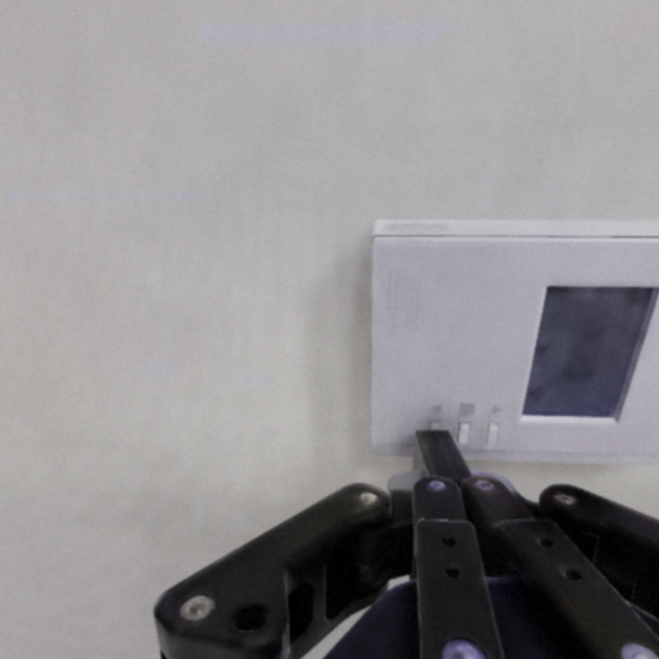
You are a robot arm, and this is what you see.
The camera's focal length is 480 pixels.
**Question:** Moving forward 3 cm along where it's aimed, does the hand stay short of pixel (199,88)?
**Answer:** No.

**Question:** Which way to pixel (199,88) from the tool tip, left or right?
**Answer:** Left.

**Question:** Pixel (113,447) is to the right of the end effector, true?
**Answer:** No.

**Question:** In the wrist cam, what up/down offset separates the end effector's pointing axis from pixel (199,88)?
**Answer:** Up: 11.6 cm.

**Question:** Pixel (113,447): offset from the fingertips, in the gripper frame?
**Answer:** Left: 13.4 cm, down: 1.8 cm and forward: 4.7 cm.

